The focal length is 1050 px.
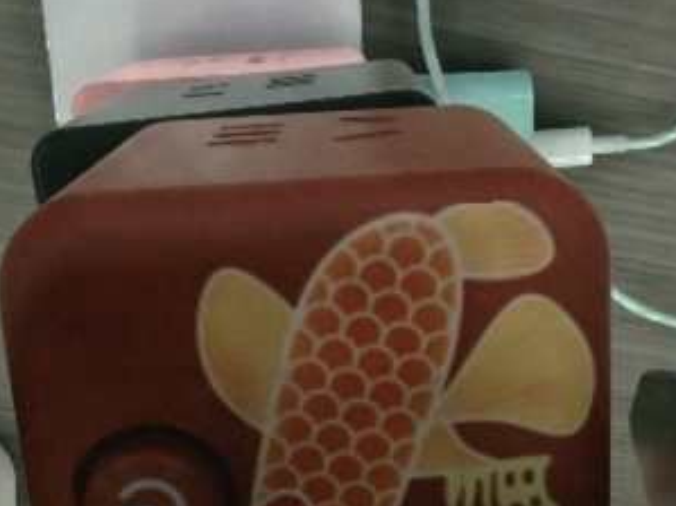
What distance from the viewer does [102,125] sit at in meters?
0.15

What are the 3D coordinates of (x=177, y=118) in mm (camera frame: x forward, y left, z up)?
(149, 22, 19)

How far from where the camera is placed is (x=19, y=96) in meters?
0.30

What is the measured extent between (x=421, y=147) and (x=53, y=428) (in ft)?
0.15

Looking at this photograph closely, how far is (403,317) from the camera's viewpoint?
0.09 metres

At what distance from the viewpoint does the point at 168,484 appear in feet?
0.32

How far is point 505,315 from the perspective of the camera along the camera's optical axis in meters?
0.09

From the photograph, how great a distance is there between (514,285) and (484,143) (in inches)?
0.86

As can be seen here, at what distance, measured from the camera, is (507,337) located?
3.71 inches

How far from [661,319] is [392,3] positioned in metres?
0.11

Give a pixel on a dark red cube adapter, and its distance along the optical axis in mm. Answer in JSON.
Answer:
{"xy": [374, 452], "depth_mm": 97}

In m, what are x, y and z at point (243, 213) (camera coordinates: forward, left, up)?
(0.093, 0.008, 0.003)

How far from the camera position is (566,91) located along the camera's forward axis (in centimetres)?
29.3

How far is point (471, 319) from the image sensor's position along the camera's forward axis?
3.70 inches

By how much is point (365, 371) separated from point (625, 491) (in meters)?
0.25

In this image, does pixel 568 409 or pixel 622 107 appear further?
pixel 622 107

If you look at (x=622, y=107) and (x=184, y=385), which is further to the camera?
(x=622, y=107)

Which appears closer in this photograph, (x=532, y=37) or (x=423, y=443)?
(x=423, y=443)
